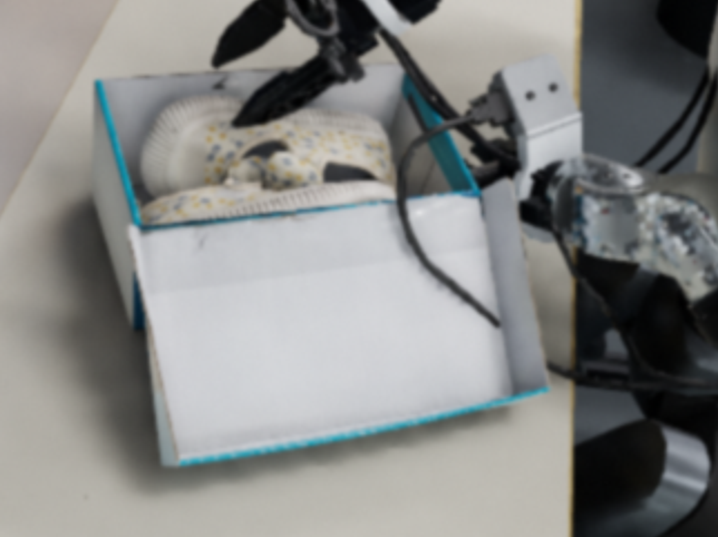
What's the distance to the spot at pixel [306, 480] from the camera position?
0.74 metres
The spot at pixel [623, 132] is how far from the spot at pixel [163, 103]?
1.67 metres
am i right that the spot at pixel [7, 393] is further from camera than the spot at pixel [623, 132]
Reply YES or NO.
NO
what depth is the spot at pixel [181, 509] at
0.72 metres
